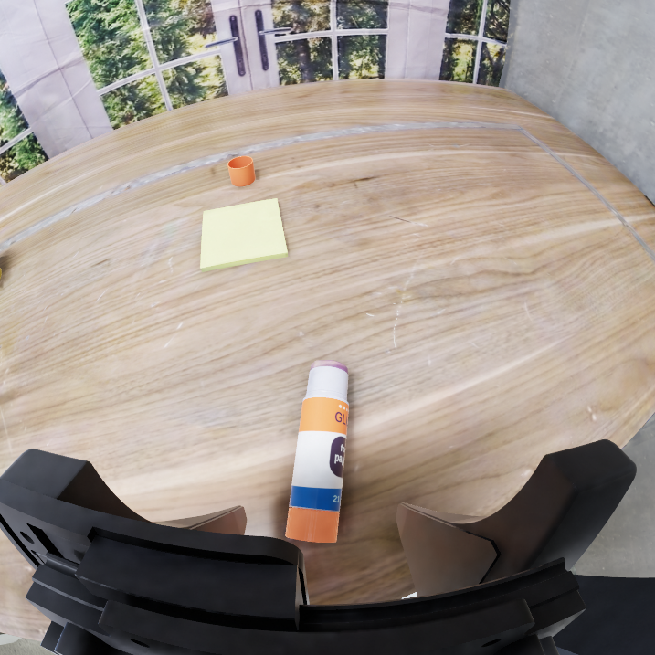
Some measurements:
Could you estimate how far point x=216, y=19 is from the camera? Round it. Answer: roughly 15 inches
Compute the depth of the small orange toy cup at x=245, y=176 in camera coordinates. Round it. Answer: roughly 13 inches
How far is point x=460, y=465 from where the picture was taken? Round it. Answer: roughly 7 inches
Give me the range from the camera to point x=459, y=332. Round it. Answer: roughly 9 inches
